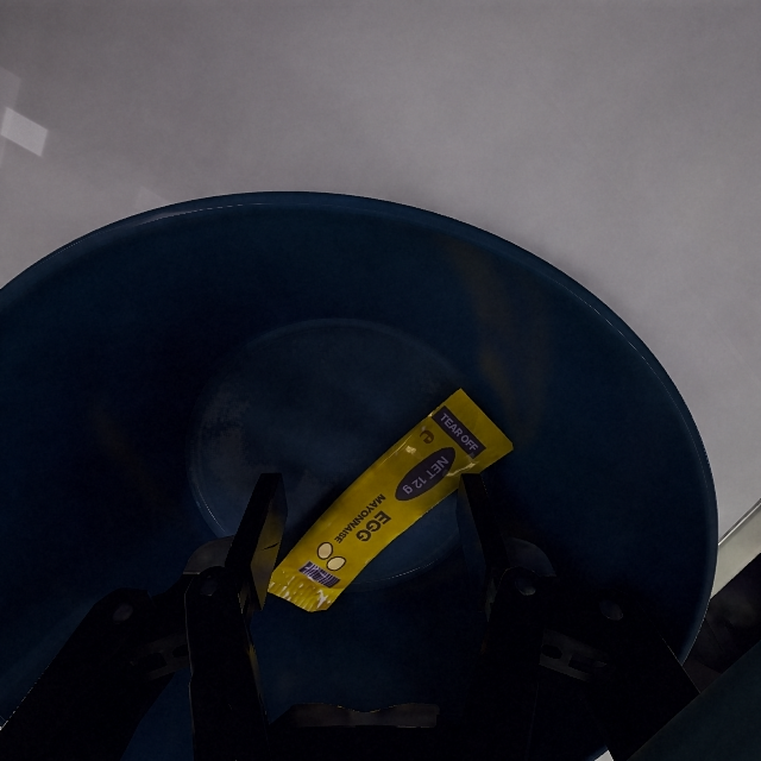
Query: What is the distance between the camera and the yellow packet (centimetres)?
Result: roughly 13.6cm
Query: will need to grip the yellow packet, how wide is it
I need it in centimetres.
Result: roughly 2.8cm
